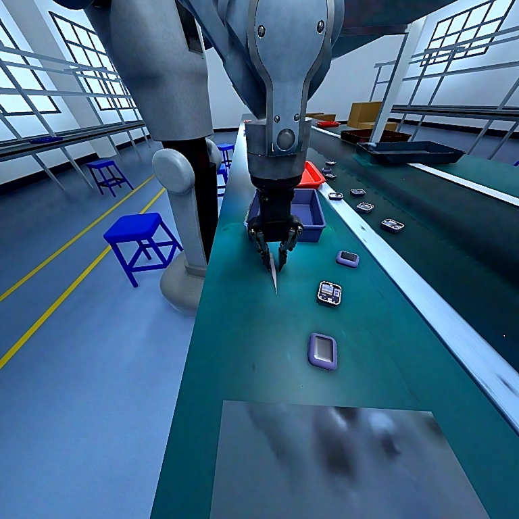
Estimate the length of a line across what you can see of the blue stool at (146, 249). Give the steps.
True span ~ 44.7 cm
Edge pixels: (124, 215), (158, 268)
Apparent span = sqrt((158 - 124)**2 + (268 - 215)**2) = 63 px
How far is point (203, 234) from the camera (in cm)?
80.0
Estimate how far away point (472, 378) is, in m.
0.21
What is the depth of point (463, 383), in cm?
21.1
